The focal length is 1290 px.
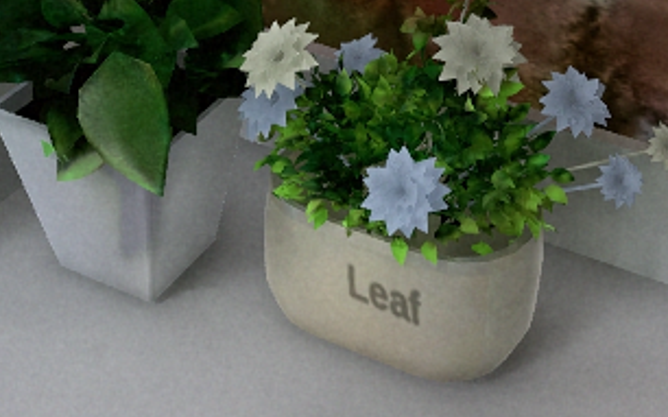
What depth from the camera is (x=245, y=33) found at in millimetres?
620

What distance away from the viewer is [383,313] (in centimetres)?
61.7

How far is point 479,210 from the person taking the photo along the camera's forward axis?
578 mm

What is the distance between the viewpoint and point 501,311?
604mm

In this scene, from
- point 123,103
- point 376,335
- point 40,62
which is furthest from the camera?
point 376,335

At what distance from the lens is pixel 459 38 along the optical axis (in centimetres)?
57.0

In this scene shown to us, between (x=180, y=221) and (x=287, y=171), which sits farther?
(x=180, y=221)

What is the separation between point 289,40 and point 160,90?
3.31 inches

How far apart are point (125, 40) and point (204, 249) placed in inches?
6.08

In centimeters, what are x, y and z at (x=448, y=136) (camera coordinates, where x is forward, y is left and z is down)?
(57.8, -5.1, -3.2)

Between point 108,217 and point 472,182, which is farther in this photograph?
point 108,217

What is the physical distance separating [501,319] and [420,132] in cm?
10.3

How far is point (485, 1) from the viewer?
594mm

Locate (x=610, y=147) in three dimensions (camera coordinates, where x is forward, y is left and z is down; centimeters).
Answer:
(66.8, -14.2, -3.2)

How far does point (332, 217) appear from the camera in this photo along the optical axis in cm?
62.7

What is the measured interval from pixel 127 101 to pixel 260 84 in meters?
0.076

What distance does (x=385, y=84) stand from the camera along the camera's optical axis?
0.592 meters
